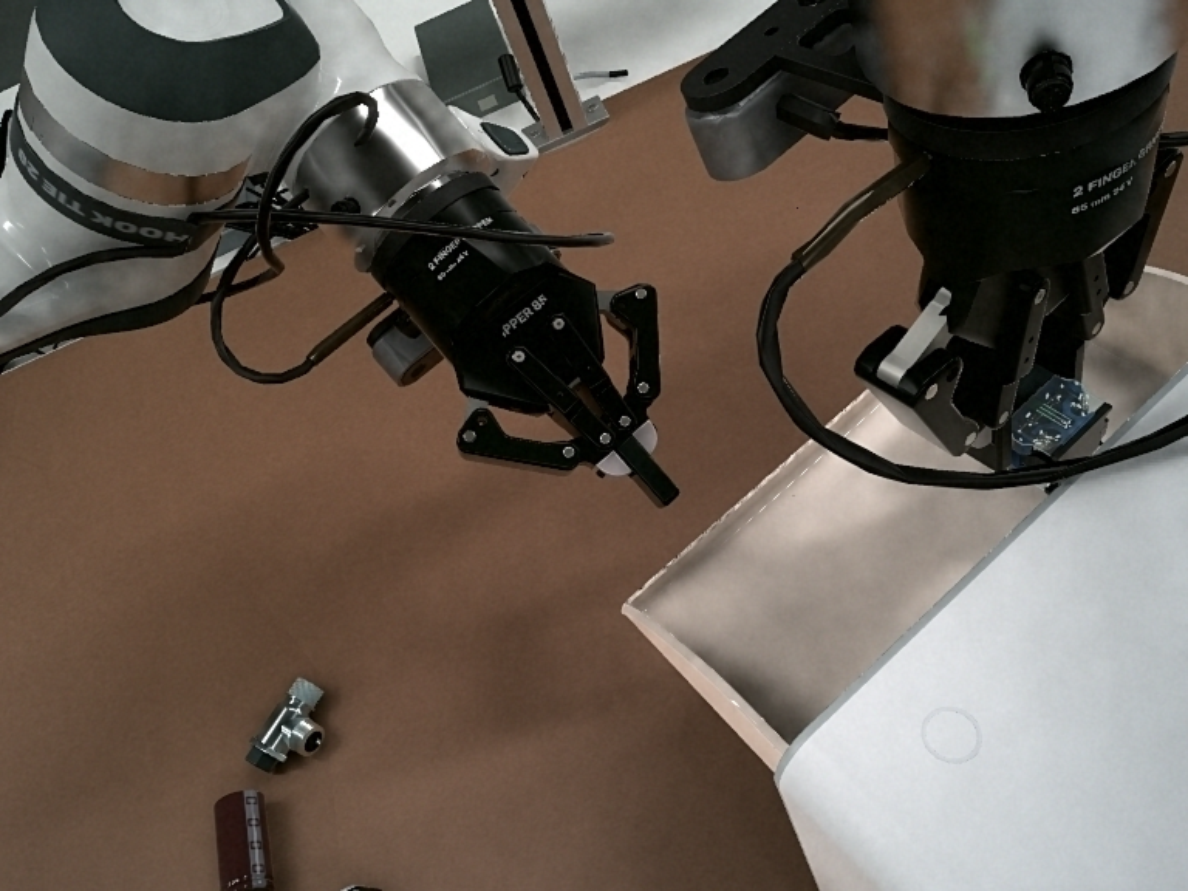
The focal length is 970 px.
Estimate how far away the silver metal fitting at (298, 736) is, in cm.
63.6
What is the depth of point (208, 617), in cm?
72.3
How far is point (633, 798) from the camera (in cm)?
55.0
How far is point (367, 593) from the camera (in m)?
0.692
